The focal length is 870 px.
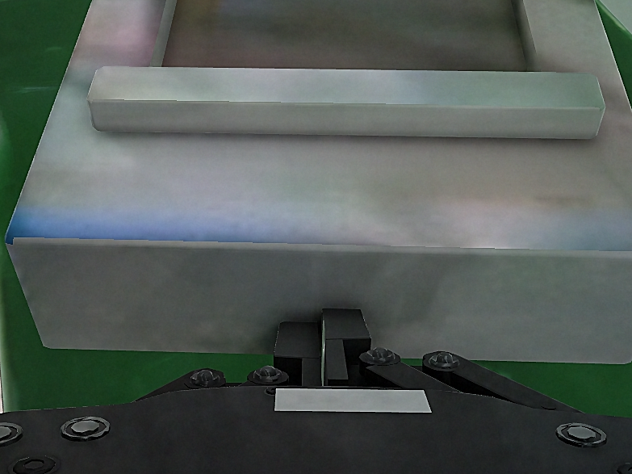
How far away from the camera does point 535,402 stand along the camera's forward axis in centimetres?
12.5

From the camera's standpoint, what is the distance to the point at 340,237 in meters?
0.16

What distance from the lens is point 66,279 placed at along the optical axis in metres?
0.16

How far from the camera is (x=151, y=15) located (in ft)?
0.67

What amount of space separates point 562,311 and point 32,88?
11.55 inches

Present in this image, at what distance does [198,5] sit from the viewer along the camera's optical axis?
21.8 cm

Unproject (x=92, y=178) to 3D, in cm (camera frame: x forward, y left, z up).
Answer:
(16.6, 4.3, 1.1)

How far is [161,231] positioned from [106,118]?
31 mm

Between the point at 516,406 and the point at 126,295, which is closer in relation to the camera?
the point at 516,406

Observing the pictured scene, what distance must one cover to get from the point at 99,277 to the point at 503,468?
9.0 centimetres

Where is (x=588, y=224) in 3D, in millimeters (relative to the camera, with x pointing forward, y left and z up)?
(158, -49, 2)

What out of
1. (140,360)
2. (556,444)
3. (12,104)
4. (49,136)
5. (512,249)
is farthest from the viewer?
(12,104)

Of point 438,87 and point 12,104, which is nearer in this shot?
point 438,87

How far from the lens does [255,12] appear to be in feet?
0.71

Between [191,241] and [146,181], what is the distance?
1.9cm

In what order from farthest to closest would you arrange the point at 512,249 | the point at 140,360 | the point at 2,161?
the point at 2,161 > the point at 140,360 > the point at 512,249

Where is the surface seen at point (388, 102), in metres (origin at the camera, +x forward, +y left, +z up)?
(0.169, -0.014, 0.026)

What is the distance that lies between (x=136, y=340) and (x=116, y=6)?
0.08 metres

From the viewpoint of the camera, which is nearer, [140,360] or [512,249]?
[512,249]

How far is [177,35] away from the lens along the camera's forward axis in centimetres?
20.8

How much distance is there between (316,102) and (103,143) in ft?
0.14

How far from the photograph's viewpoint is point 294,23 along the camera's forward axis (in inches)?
8.33

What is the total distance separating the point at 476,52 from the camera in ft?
0.67
